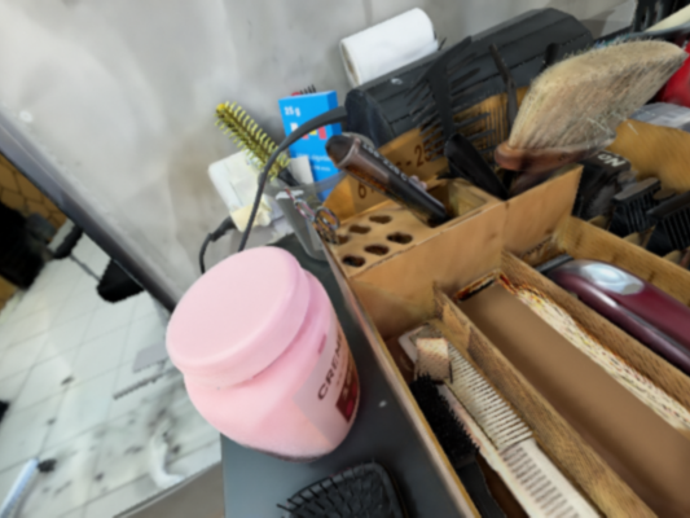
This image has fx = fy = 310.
the black curling iron located at (x=360, y=168) distance to camera ... 22.2cm
the point at (x=126, y=486) depth estimate ... 73.3cm
depth at the pink jar located at (x=271, y=421) ... 18.8cm
